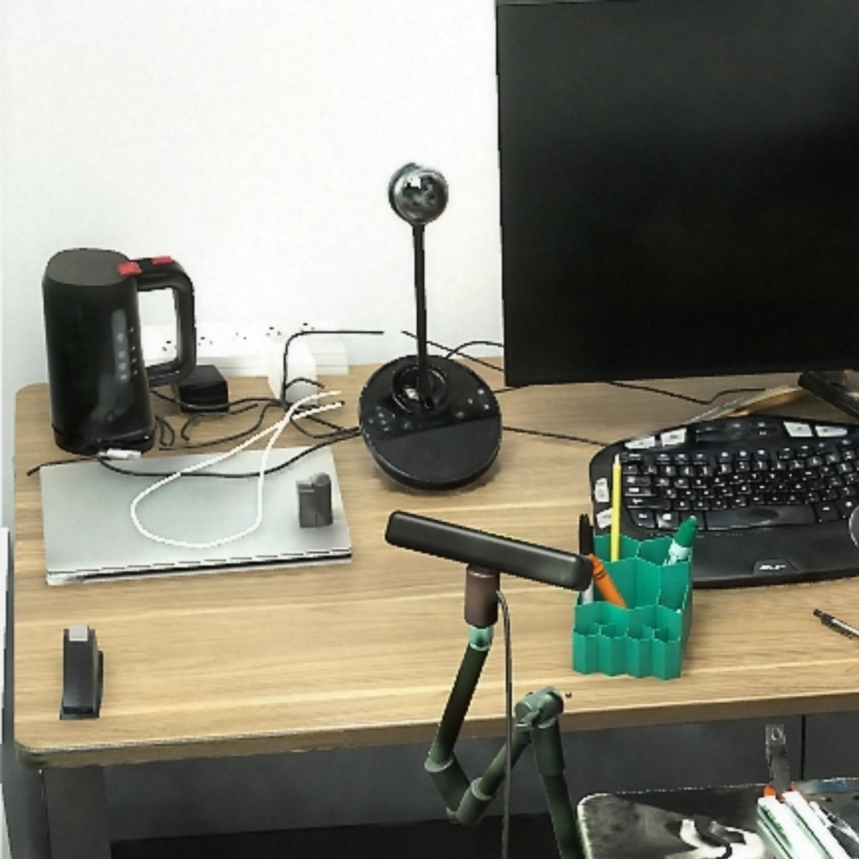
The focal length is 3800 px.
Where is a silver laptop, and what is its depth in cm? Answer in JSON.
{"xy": [114, 546], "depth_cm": 382.0}
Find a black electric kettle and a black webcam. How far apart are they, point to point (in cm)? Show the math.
Black electric kettle: at (106, 284), depth ≈ 392.6 cm
Black webcam: at (459, 405), depth ≈ 397.3 cm
Gap in the image plane ≈ 38.2 cm
Depth gap = 397.3 − 392.6 = 4.7 cm
Distance = √(gap in the image plane² + depth gap²) = √(38.2² + 4.7²) = 38.5 cm
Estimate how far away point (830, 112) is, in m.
3.843
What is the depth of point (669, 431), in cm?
394.8
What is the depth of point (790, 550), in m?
3.800
